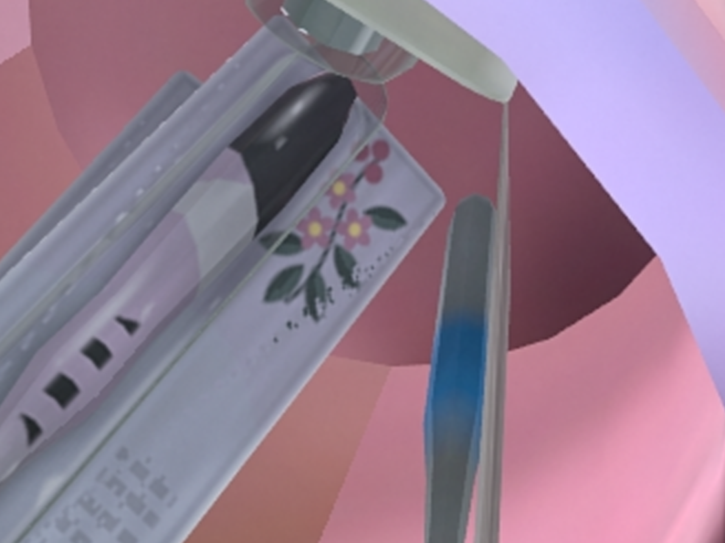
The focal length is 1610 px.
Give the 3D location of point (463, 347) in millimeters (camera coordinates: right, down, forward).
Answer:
(16, 12, 257)

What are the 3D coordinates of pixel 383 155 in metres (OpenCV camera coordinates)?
(0.005, -0.026, 0.364)

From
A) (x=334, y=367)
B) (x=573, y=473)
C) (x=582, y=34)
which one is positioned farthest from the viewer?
(x=334, y=367)

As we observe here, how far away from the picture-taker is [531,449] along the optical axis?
34.4 cm

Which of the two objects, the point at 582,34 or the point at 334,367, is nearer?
the point at 582,34

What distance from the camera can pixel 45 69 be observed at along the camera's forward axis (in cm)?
38.5

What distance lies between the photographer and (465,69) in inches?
5.89

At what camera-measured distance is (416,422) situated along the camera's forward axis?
0.37m

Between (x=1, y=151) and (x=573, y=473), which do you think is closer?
(x=573, y=473)

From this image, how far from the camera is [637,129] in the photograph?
15.1 cm

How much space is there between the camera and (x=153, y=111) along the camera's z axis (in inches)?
14.33

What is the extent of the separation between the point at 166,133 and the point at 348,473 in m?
0.09

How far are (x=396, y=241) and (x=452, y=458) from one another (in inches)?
5.16

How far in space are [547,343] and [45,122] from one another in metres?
0.13

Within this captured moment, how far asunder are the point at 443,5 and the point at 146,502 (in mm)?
169

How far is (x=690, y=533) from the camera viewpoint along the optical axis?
251 millimetres

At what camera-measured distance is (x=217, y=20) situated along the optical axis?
367 mm

